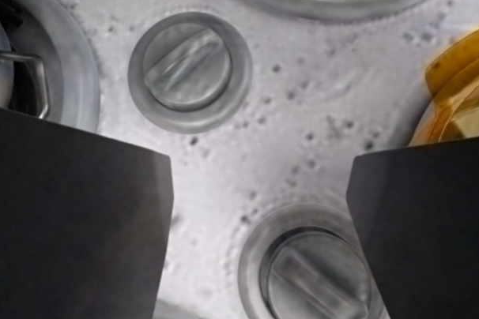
<question>Sideways adjustment for the stove knob @ (321, 309), in cm? Just the number. Use signs: + is left.</question>
<answer>-2.4</answer>
<question>if the hand moves 3 cm straight ahead, does it still fall short of the stove knob @ (321, 309)
Answer yes or no.</question>
<answer>no</answer>
